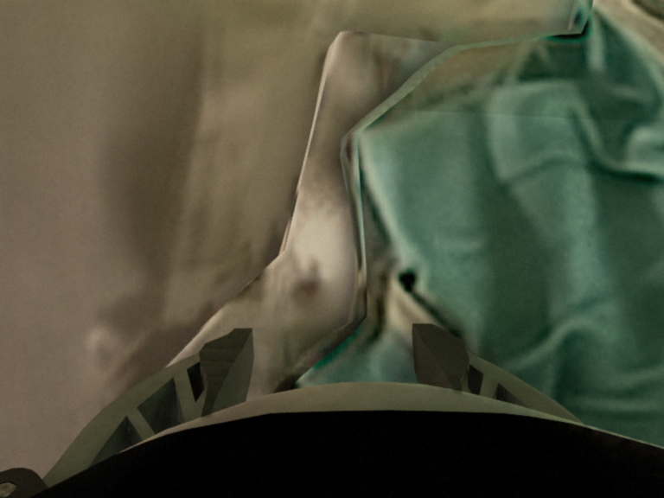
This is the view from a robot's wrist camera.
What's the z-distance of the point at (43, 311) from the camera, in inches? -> 7.4
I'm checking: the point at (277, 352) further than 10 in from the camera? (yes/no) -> No
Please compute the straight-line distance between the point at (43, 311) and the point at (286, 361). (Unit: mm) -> 75
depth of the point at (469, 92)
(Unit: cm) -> 17.0
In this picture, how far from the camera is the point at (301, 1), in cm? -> 21.6
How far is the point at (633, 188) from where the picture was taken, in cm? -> 16.3
